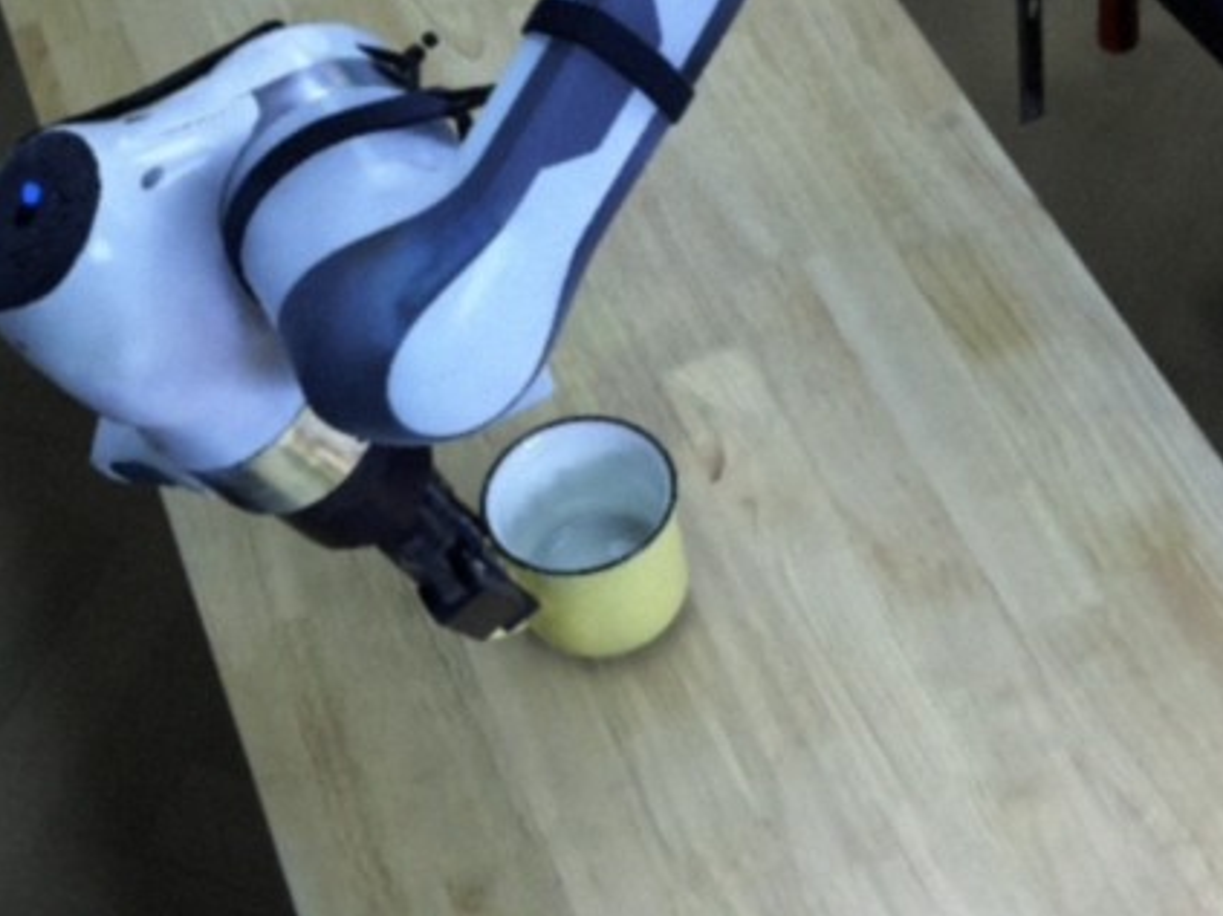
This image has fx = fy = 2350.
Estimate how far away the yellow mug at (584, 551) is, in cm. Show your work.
True span ≈ 11.9 cm
Edge pixels: (570, 416), (596, 655)
Apparent span = √((596 − 570)² + (655 − 416)²) = 240 px
Depth = focal length × true span / apparent span = 2350 × 11.9 / 240 = 116.5 cm
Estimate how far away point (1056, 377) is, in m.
1.25
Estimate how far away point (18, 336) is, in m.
0.85
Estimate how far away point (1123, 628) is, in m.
1.15
